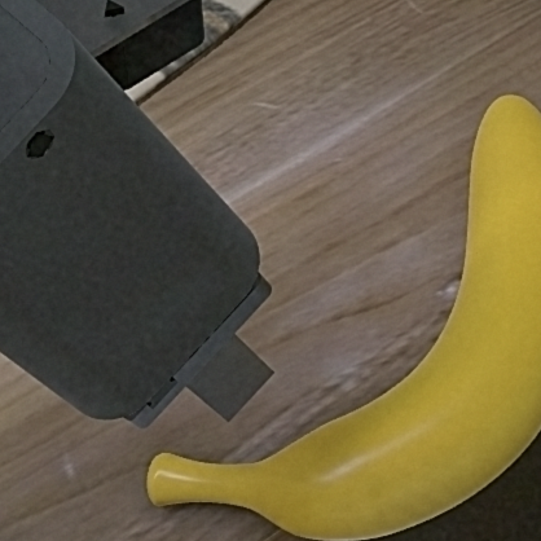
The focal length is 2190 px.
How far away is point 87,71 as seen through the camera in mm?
341

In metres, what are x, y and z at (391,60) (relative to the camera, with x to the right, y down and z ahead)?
(0.040, -0.069, 0.721)

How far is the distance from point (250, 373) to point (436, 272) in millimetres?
182

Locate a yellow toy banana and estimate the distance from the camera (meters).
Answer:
(505, 276), 0.600 meters

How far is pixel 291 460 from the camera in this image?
0.57 m

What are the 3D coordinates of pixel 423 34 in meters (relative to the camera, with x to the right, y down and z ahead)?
(0.051, -0.078, 0.728)

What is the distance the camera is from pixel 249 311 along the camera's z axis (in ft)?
1.38

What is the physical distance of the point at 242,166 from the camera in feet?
2.27

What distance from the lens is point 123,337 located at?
386 millimetres

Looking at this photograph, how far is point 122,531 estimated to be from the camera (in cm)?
59.4

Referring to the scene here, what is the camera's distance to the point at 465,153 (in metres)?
0.69

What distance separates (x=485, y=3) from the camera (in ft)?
2.42
